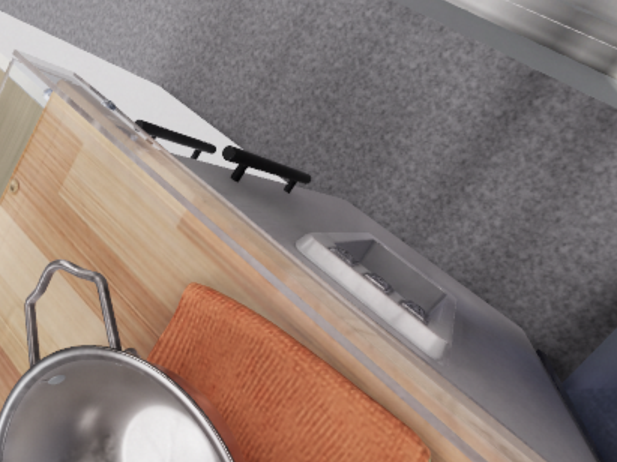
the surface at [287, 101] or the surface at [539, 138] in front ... surface at [539, 138]
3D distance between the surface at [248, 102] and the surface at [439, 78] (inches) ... 14.1
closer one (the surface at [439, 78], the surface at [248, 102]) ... surface at [439, 78]
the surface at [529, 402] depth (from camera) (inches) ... 11.9
